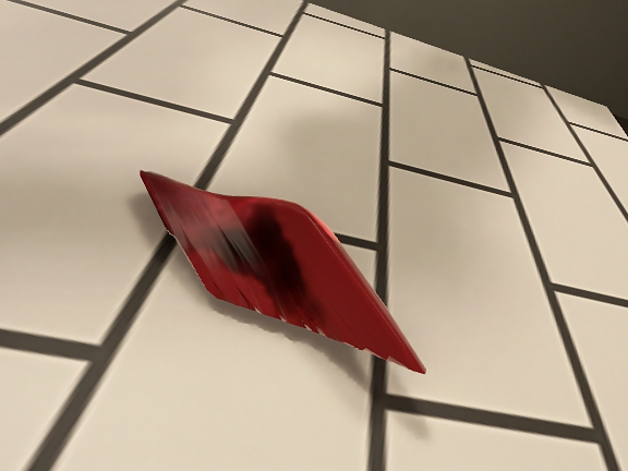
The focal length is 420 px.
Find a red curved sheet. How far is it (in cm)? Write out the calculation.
Location: (297, 264)
Opposite edges: (266, 315), (306, 208)
Size in pixels = √((306 - 266)² + (315 - 208)²) = 114 px
Physical size ≈ 3.1 cm
Distance from the camera = focal length · physical size / size in pixels = 420 · 3.1 / 114 = 11.4 cm
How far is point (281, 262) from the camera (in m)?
0.12
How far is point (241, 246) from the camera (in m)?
0.12
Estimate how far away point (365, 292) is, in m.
0.10
